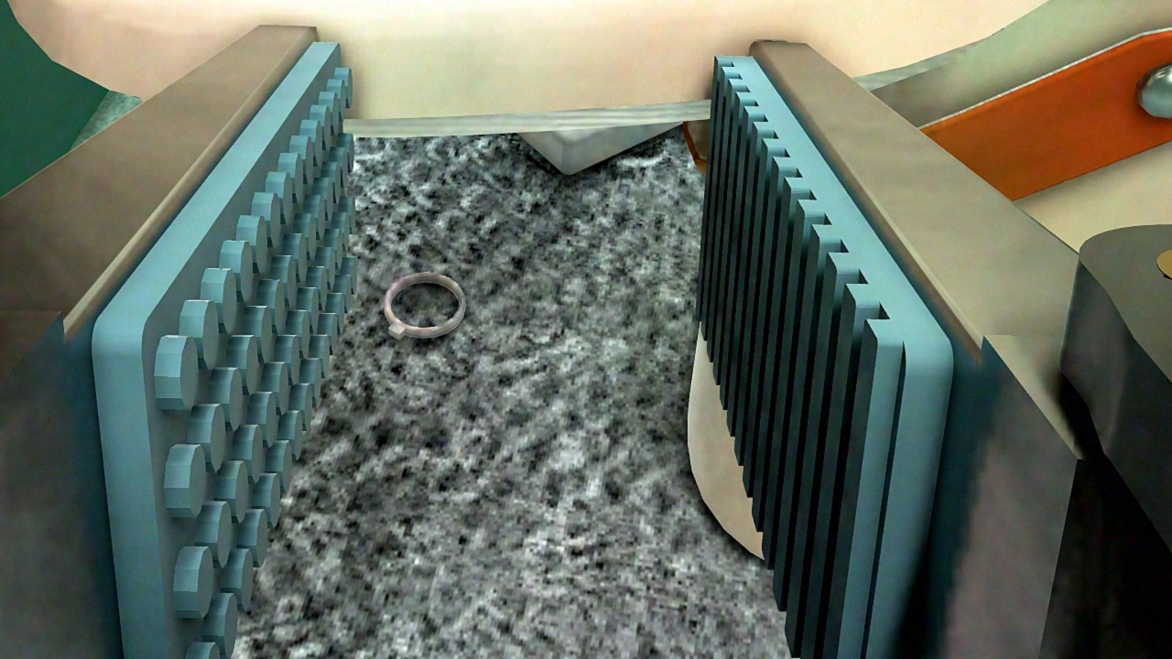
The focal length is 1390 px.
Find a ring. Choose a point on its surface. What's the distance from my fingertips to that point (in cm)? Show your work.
Where the fingertips would meet: pixel (531, 186), depth ≈ 11.3 cm
Ring: pixel (428, 332), depth ≈ 33.2 cm
Ahead = object depth - fingertip depth = 33.2 - 11.3 = 21.9 cm
Right of the fingertips ≈ -3.3 cm
Down from the fingertips ≈ 1.2 cm
Straight-line distance = √(ahead² + right² + down²) = √(21.9² + (-3.3)² + 1.2²) = 22.2 cm
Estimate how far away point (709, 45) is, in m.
0.111
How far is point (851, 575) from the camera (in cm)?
6.1
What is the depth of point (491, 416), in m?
0.320
